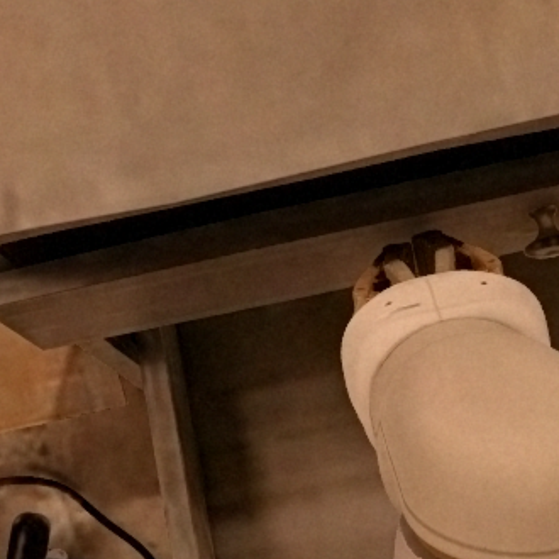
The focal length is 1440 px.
Depth estimate for pixel (193, 420), please.
A. 109 centimeters B. 68 centimeters
Answer:
A
Which would the camera see as farther away: pixel (243, 58) or pixel (429, 488)?
A. pixel (243, 58) B. pixel (429, 488)
Answer:
A
In this picture, how far from the camera is pixel (322, 490)?
A. 194 centimeters B. 107 centimeters C. 59 centimeters
Answer:
B
Using depth, how far is pixel (405, 16) from pixel (429, 488)?
A. 34 centimeters B. 24 centimeters
Answer:
B
Between pixel (182, 366) and pixel (409, 285), which is further from where the shot was taken?
A. pixel (409, 285) B. pixel (182, 366)
Answer:
B
What's the range from the camera to pixel (405, 16)?
A. 31 centimeters B. 64 centimeters
Answer:
B
Measure the straight-line distance from pixel (243, 58) to pixel (193, 420).
A. 97 centimeters B. 13 centimeters C. 25 centimeters D. 50 centimeters
Answer:
D
